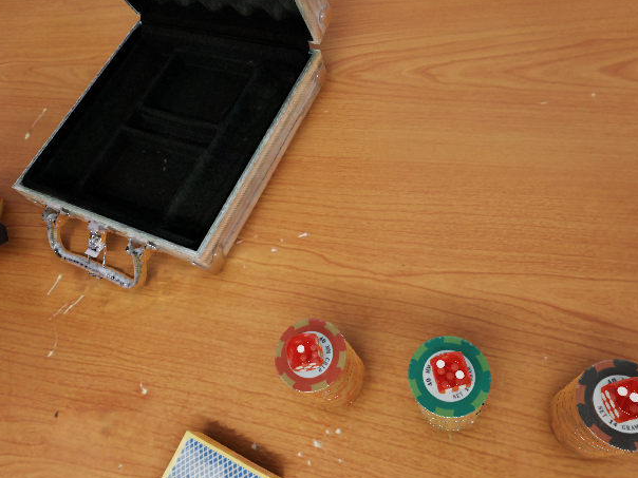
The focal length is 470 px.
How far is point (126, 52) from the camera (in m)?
0.46
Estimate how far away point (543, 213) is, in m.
0.33
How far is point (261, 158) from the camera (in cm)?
36.8
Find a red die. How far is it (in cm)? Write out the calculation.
Pixel: (298, 352)
Opposite edges: (300, 334), (309, 370)
Size in the image = √((309 − 300)² + (370 − 334)²) = 37 px
Physical size ≈ 1.9 cm
Depth = focal length × physical size ÷ size in the image = 470 × 1.9 ÷ 37 = 24.1 cm
